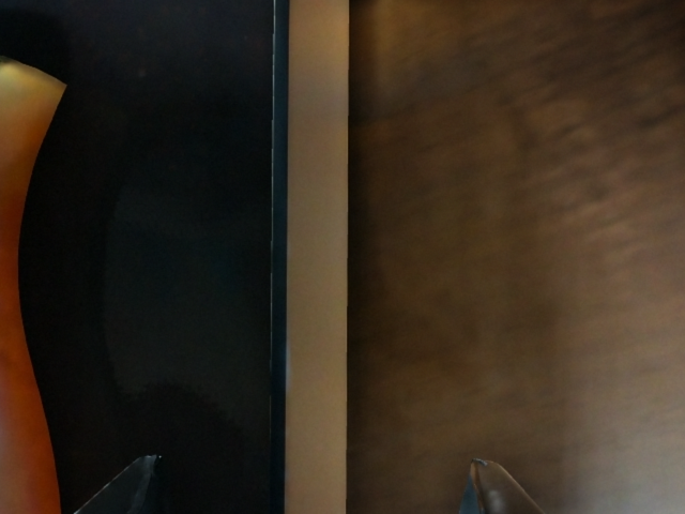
Depth-wise, along the approach, pixel <488, 194> lies in front of the fingers by 3.6 cm.
Pixel <313, 224> appears at a camera distance of 9.3 cm.
From the viewpoint of this photo, pixel <173, 223> is 13.1 cm away.
The in-plane displacement between the gripper axis and pixel <173, 223> amounts to 2.5 cm left and 1.7 cm up.
To grasp pixel <488, 194>, the jaws have to slide right.
From the hand camera's perspective, pixel <488, 194> is offset from the gripper centerline by 2.7 cm up.
